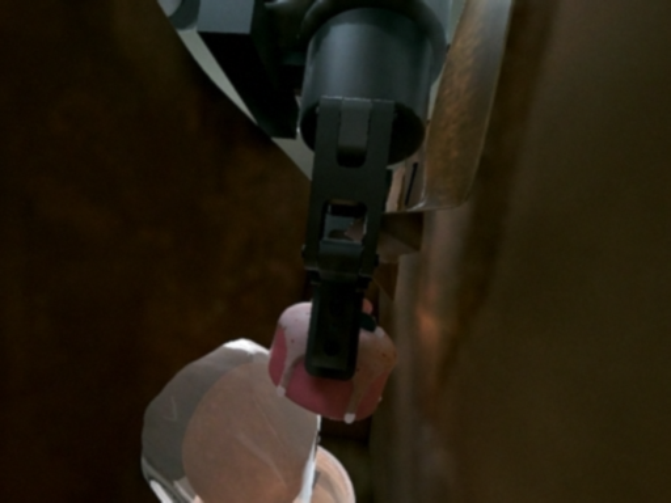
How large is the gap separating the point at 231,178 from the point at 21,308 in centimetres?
10.9

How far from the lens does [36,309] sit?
6.4cm

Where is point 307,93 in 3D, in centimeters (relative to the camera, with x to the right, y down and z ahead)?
(-1.5, -8.2, 12.7)

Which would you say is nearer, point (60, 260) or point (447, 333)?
point (60, 260)

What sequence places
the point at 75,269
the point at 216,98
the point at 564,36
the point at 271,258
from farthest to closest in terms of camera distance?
the point at 271,258
the point at 216,98
the point at 75,269
the point at 564,36

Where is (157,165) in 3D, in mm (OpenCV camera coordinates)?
(-73, -35, 101)

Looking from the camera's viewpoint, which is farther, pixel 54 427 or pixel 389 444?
pixel 389 444

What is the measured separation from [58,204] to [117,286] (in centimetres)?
3.1

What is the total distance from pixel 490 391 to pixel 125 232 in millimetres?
127

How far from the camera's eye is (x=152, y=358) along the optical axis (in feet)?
0.336

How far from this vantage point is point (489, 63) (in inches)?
2.35

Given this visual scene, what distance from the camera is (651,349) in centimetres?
3.2

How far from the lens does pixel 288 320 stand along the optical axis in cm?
12.3

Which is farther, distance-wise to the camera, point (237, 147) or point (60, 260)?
point (237, 147)

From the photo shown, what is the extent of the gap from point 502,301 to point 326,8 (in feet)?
0.489

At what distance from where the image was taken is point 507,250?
64 millimetres

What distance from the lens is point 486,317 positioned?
0.233 ft

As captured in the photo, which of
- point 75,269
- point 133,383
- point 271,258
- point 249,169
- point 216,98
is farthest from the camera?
point 271,258

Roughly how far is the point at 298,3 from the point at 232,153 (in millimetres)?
82

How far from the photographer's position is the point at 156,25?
95mm

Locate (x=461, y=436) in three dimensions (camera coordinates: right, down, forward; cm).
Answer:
(4.1, 6.0, 7.9)

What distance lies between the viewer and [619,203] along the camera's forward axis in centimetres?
3.8

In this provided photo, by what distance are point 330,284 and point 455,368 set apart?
2.13 inches
